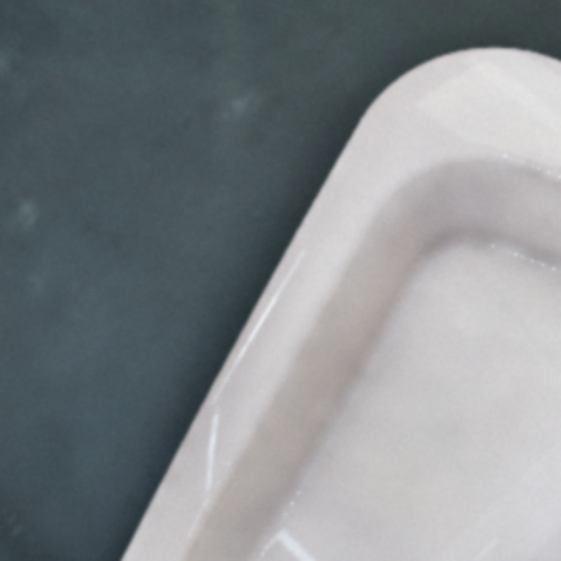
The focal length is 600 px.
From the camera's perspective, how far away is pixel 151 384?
0.232 feet

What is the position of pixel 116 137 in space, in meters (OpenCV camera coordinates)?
(-0.021, -0.019, 0.073)

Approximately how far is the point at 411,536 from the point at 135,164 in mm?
56

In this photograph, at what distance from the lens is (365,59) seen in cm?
7.0

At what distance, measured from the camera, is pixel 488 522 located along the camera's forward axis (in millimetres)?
62

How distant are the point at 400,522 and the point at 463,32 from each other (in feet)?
0.197

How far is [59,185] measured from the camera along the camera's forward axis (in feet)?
0.242

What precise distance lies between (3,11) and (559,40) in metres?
0.077

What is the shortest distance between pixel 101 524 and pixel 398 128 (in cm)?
5.9

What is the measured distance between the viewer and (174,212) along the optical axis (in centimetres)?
7.2

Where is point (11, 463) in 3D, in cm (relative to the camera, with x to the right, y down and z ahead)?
(-3.7, 2.4, 7.2)

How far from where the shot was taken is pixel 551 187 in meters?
0.055

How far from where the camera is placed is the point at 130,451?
7.1cm

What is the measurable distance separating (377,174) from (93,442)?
0.155ft

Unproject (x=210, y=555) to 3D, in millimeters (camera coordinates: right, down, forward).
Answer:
(-8, 29, 59)

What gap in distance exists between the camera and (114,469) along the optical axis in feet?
0.232

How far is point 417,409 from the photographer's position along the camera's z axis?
6.4cm
